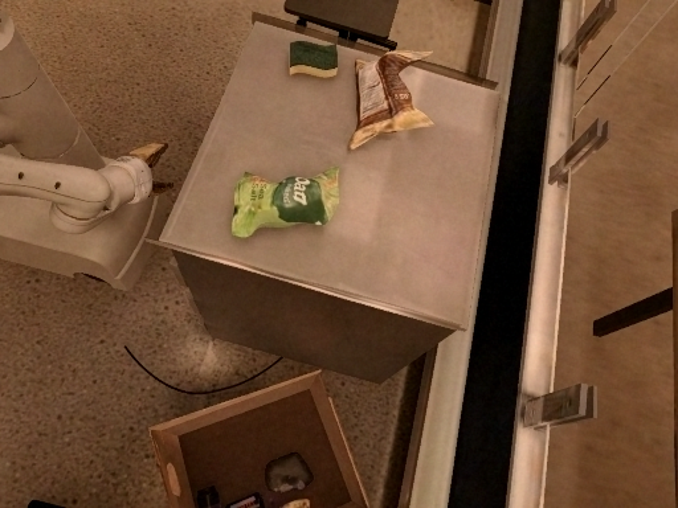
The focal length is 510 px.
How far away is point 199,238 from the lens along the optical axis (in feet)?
3.255

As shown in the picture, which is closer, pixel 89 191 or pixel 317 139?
pixel 89 191

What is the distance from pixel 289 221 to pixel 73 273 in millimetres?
1061

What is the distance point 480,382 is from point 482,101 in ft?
2.273

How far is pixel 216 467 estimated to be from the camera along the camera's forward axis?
5.307ft

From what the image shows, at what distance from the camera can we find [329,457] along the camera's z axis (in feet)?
5.482

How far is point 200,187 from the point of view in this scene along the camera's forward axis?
1.034 meters

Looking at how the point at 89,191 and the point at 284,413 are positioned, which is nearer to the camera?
the point at 89,191

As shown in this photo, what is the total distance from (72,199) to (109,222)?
2.399 ft

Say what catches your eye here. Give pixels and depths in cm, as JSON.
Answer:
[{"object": "green chip bag", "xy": [258, 199], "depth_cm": 96.4}, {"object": "brown chip bag", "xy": [379, 78], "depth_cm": 111.8}]

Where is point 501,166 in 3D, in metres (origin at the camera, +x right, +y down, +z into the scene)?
(0.524, -0.284, 1.647)

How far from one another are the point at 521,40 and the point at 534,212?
92.2cm

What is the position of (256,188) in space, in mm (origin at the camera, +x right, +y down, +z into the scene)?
(-157, -124, 968)

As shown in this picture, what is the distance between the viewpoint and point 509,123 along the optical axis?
5.565 feet

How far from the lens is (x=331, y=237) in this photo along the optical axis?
3.374 feet

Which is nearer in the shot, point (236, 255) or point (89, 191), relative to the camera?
point (89, 191)

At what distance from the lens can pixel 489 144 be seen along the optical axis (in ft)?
3.822

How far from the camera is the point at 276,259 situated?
0.995 metres
